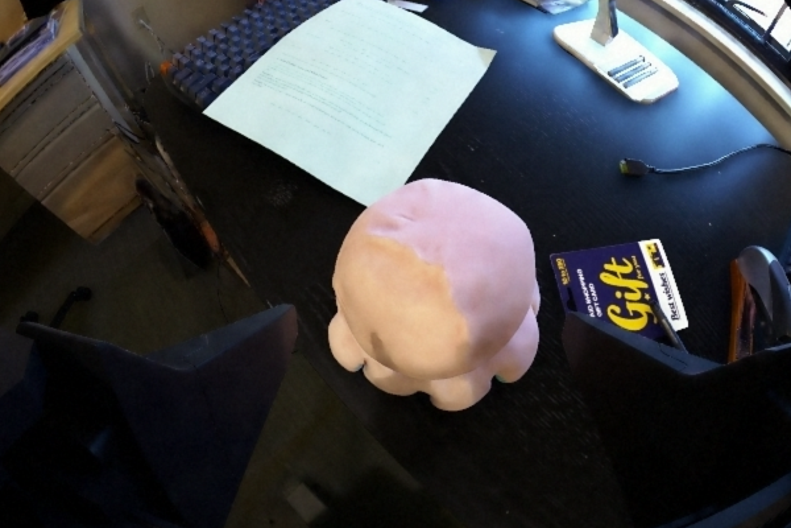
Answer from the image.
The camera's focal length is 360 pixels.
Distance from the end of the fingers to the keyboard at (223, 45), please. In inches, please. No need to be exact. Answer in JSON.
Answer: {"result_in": 17}
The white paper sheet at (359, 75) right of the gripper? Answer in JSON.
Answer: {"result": false}
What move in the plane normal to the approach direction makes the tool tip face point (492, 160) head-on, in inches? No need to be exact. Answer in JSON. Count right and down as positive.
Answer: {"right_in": 3, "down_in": -2}
